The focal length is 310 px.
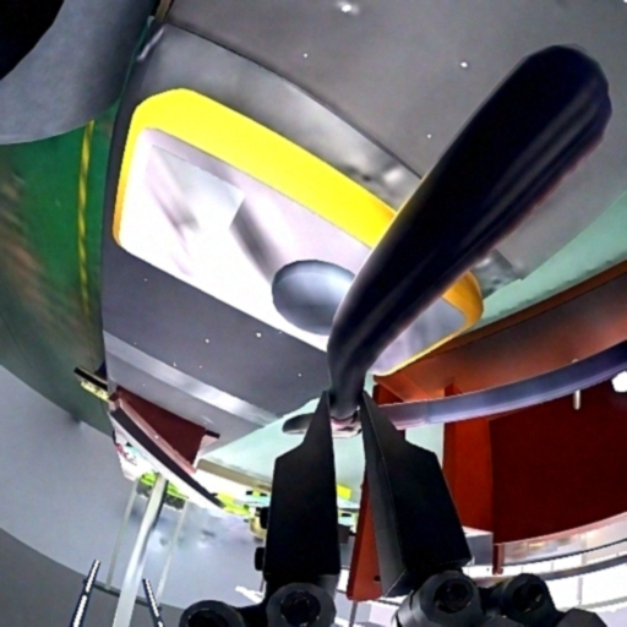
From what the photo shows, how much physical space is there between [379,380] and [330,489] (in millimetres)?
189

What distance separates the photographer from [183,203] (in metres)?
0.105

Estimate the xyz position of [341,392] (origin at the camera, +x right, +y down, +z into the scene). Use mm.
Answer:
(7, 19, 72)

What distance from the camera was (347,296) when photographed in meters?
0.048

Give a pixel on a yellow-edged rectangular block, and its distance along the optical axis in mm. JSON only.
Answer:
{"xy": [266, 214], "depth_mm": 105}

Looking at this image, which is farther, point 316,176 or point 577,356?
point 577,356

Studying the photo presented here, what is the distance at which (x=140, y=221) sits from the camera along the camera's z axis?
113mm

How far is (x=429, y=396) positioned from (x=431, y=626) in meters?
0.228

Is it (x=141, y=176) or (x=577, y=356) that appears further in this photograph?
(x=577, y=356)

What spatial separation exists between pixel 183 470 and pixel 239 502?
1093mm

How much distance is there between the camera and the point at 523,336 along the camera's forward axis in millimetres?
170

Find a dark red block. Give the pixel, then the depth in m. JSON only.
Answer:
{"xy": [164, 431], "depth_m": 0.381}

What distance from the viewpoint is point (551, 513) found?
15.1 centimetres

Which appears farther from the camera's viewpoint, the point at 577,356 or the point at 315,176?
the point at 577,356

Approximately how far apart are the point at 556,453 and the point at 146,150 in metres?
0.320

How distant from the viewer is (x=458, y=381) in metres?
0.217

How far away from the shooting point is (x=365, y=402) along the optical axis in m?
0.083

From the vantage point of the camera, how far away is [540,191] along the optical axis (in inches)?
0.83

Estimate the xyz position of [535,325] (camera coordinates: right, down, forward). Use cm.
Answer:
(14.0, 0.7, 16.1)
